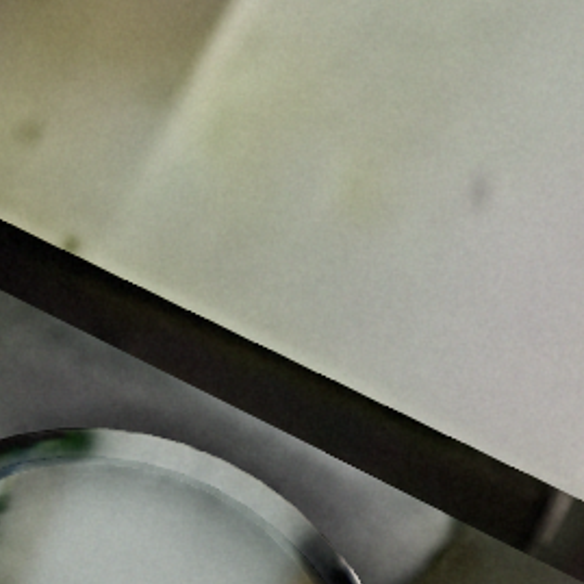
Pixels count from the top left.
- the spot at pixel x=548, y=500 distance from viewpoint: 18.8 centimeters.
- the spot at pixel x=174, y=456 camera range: 19.5 centimeters.
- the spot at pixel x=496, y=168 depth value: 17.9 centimeters.
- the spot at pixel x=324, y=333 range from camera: 18.0 centimeters.
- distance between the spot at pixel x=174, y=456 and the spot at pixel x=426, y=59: 10.3 centimeters.
